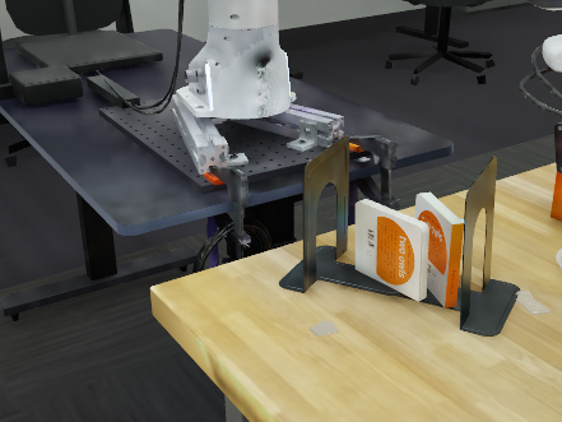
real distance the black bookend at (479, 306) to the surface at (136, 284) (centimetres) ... 167.5
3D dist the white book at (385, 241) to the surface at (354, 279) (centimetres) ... 6.5
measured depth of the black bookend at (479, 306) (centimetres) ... 84.5
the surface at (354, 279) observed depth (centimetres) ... 89.9
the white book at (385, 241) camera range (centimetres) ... 86.4
